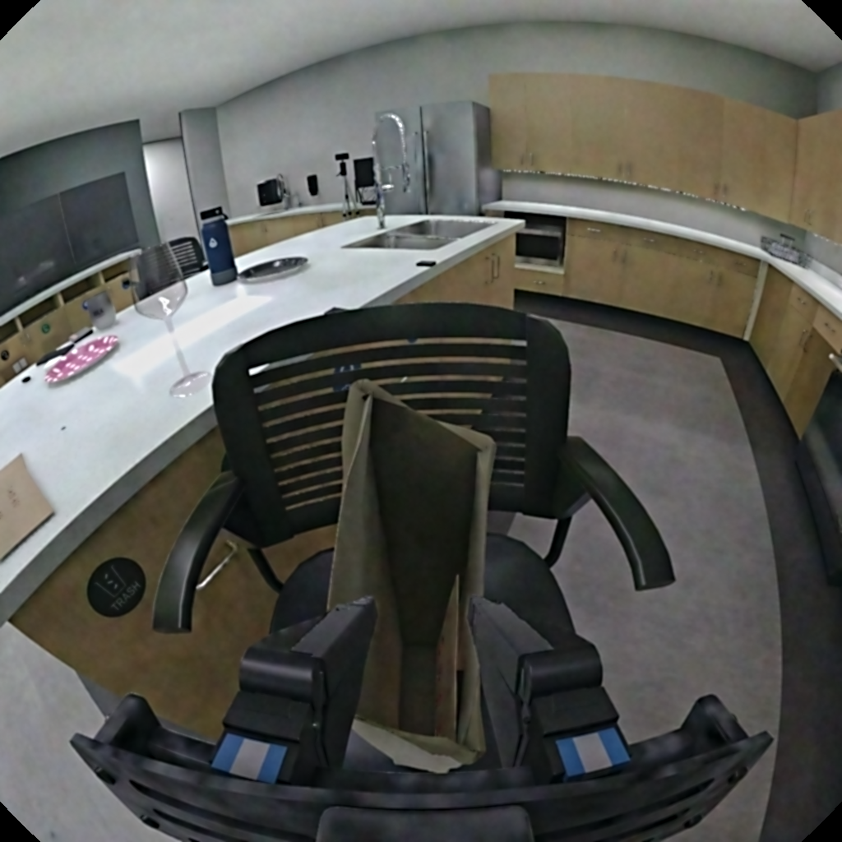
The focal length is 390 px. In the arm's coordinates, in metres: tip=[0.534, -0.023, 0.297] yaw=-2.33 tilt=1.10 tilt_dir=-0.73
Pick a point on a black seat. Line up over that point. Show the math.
Black seat: at (568, 474)
Spot straight below the gripper: (438, 725)
Gap right in the image ≈ 0.191 m
Gap up in the image ≈ 0.288 m
Image right, in the arm's axes = (cos(yaw), sin(yaw)) = (cos(-2.33), sin(-2.33)) = (-0.688, -0.725)
Image up, in the arm's axes = (-sin(yaw), cos(yaw)) = (0.725, -0.688)
Move = gap right * image right + gap up * image up = 0.191 * (-0.688, -0.725) + 0.288 * (0.725, -0.688) = (0.077, -0.337) m
New position = tip + move = (0.534, -0.023) + (0.077, -0.337) = (0.611, -0.360) m
Length of the move = sqrt(0.077^2 + (-0.337)^2) = 0.346 m
Already lined up (within 0.02 m)? 0.346 >= 0.02, so no
